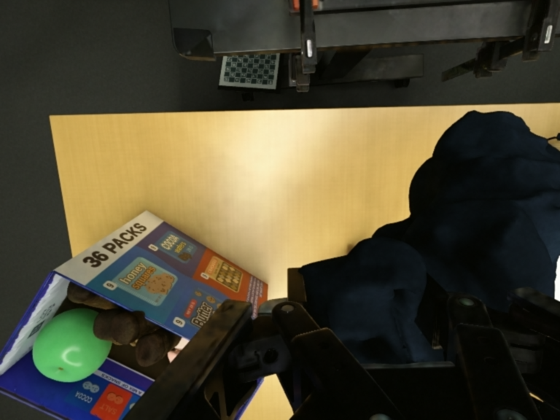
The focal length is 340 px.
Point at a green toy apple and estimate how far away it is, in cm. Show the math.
Position in the image: (73, 354)
Edge pixels: (56, 315), (84, 377)
Size in the image = √((84 − 56)² + (377 − 315)²) = 68 px
True size ≈ 7.7 cm
Depth = focal length × true size ÷ size in the image = 340 × 7.7 ÷ 68 = 38.5 cm
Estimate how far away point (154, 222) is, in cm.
52.5
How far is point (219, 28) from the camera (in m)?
0.410
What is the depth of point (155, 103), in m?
1.230
